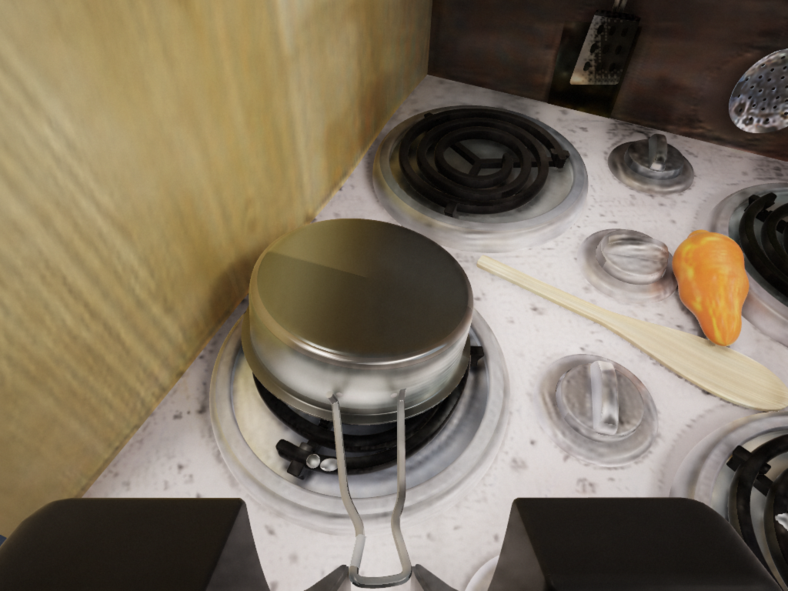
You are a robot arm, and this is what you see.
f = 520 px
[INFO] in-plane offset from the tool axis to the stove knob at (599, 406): Right by 9.1 centimetres, up by 0.6 centimetres.
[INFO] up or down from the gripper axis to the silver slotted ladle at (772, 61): Up.
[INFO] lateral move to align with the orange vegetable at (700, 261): Right by 15.6 centimetres.
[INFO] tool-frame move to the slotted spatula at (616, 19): Right by 14.6 centimetres, up by 16.7 centimetres, forward by 25.5 centimetres.
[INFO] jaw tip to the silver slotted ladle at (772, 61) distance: 34.8 centimetres.
